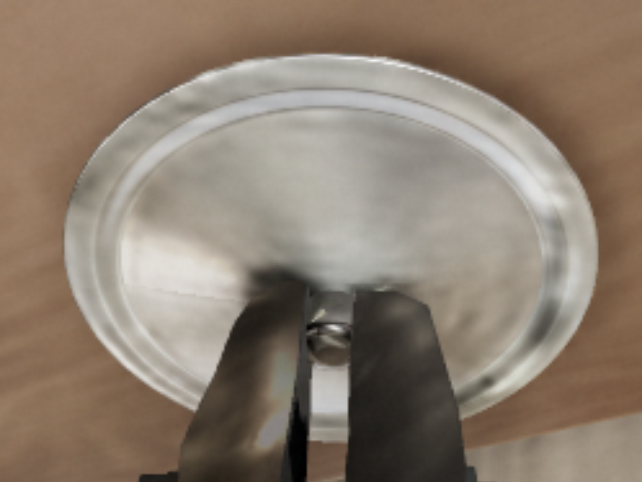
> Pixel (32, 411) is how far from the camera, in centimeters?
Approximately 15.5 cm.
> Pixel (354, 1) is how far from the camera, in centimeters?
Approximately 8.6 cm.
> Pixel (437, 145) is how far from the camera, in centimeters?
Approximately 9.6 cm.
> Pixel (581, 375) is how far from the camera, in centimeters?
Approximately 13.7 cm.
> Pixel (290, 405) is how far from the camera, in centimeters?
Approximately 8.6 cm.
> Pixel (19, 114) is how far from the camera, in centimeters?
Approximately 10.1 cm.
